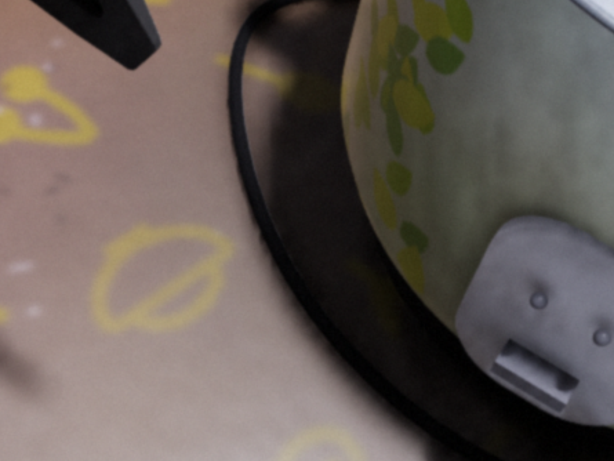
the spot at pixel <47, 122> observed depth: 19.5 in
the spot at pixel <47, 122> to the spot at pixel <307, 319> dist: 5.3 in
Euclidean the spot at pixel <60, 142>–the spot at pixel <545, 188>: 8.9 in
